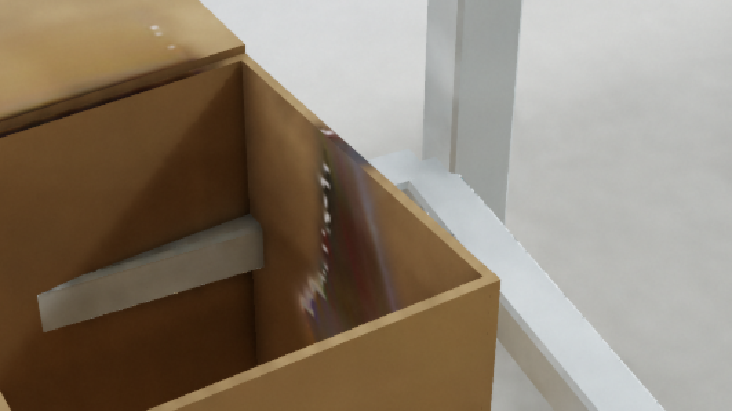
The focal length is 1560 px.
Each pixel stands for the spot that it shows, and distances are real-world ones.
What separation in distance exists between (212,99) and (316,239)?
0.103 m

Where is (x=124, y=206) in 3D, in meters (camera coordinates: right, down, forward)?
(-0.144, 0.000, 0.933)

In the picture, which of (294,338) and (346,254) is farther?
(294,338)

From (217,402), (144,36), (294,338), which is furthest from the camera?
(294,338)

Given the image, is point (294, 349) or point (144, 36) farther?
point (294, 349)

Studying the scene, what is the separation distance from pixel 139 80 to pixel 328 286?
0.538 feet

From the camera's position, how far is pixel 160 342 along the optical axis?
101.2 centimetres

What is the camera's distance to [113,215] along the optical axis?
36.70 inches

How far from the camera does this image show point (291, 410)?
73.9 cm

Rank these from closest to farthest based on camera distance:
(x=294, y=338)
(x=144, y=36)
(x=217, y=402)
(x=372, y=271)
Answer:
(x=217, y=402) → (x=372, y=271) → (x=144, y=36) → (x=294, y=338)

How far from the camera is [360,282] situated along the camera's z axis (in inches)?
35.02

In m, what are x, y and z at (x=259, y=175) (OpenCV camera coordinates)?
(-0.065, -0.018, 0.958)

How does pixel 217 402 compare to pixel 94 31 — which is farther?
pixel 94 31

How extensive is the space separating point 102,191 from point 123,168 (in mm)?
18

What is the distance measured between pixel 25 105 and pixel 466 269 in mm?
272

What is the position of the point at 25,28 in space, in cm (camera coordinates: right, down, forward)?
(-20.4, -10.6, 93.6)

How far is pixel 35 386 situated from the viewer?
973 mm

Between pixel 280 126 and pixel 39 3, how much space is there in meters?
0.178

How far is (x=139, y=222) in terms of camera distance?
94.6 centimetres

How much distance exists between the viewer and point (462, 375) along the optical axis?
795mm

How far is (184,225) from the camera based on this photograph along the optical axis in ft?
3.173

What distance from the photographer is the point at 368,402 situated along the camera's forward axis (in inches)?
30.17
